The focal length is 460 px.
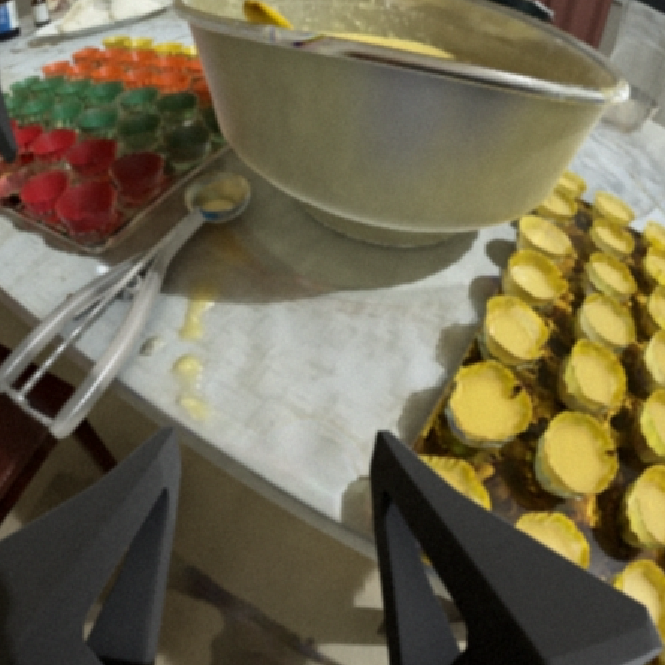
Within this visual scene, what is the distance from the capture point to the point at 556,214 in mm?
308

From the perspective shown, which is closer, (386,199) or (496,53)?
(386,199)

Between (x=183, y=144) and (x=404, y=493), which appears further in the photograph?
(x=183, y=144)

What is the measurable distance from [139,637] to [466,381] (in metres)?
0.175

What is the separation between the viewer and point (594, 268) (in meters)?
0.273

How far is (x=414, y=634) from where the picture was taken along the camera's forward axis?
8.1 centimetres

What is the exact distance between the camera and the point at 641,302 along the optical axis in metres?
0.295

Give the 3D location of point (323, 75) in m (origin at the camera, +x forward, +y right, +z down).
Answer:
(0.155, -0.001, -0.098)

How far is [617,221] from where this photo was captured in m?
0.331

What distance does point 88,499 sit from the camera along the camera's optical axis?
6.3 cm

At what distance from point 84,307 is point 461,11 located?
0.370m

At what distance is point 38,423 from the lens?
57.7cm

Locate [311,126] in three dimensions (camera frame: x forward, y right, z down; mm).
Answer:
(182, -7, -88)

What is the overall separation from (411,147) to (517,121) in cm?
4.6

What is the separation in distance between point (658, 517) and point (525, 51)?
331 mm

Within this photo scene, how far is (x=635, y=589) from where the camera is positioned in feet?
0.495

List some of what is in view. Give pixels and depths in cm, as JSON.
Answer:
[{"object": "green baking cup", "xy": [144, 127], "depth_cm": 34.6}, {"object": "red baking cup", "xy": [54, 186], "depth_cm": 28.3}, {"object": "silver metal batter scoop", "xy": [205, 195], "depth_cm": 30.3}]
